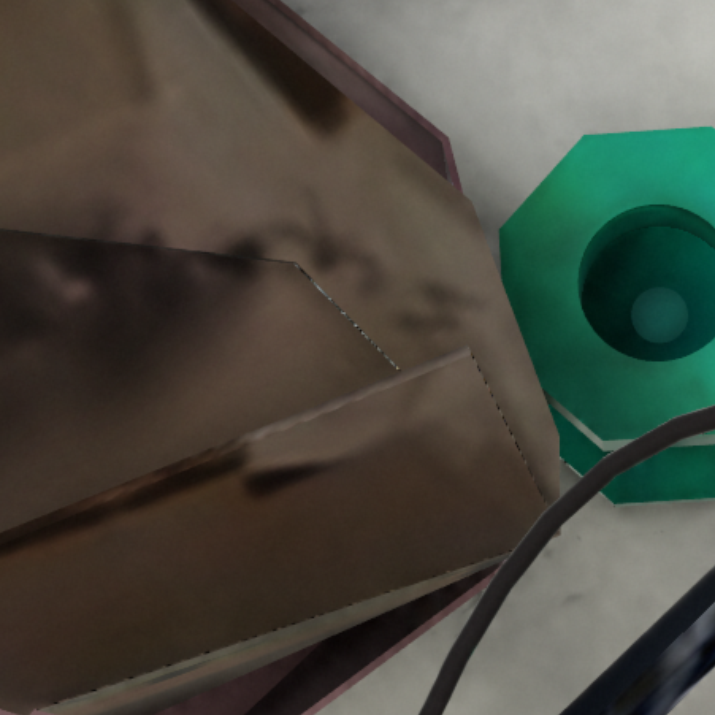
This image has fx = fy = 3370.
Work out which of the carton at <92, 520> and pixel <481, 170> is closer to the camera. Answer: the carton at <92, 520>
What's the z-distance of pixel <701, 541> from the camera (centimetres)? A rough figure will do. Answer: 155 cm
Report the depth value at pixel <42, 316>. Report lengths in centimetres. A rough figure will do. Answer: 104 cm
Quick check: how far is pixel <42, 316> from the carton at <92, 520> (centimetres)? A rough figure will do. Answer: 11 cm
